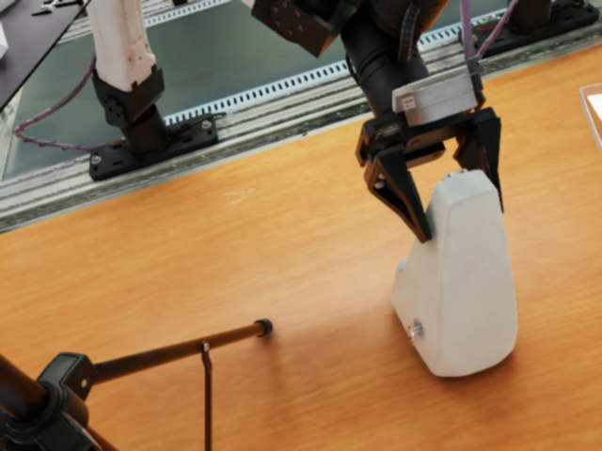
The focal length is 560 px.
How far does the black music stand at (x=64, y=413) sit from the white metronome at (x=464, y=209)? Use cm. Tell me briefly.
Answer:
My estimate is 29.0 cm.
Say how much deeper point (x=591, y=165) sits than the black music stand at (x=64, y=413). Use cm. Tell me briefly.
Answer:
Depth difference is 38.4 cm.
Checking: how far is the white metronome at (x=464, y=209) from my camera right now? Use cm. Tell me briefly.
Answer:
The depth is 41.0 cm.
